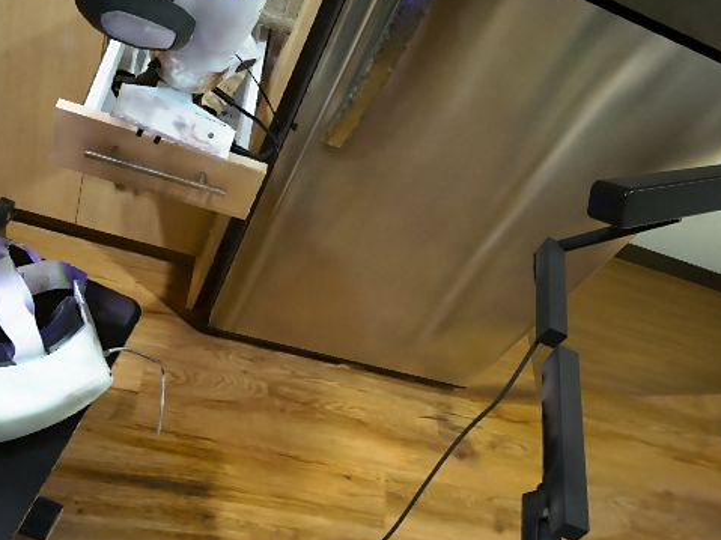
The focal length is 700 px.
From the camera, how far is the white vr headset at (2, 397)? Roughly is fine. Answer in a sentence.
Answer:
It's about 0.7m away.
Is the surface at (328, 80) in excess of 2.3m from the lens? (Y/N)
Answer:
N
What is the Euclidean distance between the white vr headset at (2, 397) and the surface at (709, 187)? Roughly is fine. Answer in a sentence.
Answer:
I'd say 0.7m.
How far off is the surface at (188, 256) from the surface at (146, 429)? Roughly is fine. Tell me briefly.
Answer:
Estimated: 0.5m.
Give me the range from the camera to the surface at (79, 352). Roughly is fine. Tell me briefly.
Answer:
Roughly 0.8m.
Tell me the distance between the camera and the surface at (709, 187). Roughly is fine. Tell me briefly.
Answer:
Around 0.5m.
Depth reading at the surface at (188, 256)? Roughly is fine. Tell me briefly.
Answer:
Maybe 1.9m.
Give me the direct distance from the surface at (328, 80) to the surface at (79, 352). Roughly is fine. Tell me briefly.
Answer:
Estimated: 0.6m.
